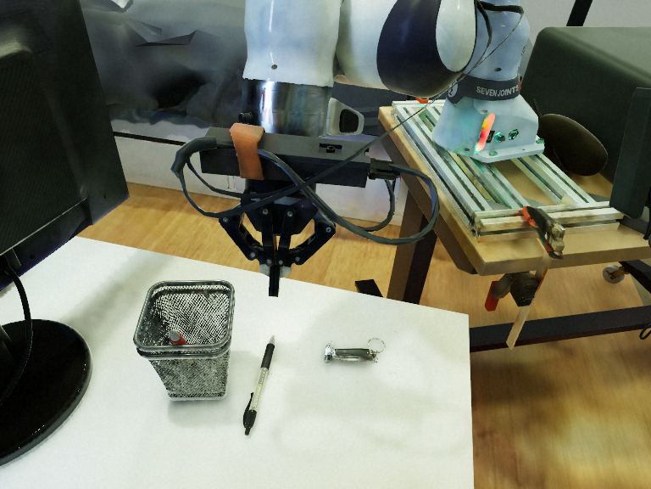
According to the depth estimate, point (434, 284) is 70.0 inches from the camera.
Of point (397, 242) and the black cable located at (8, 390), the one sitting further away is the black cable located at (8, 390).
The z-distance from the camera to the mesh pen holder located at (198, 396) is 21.0 inches.
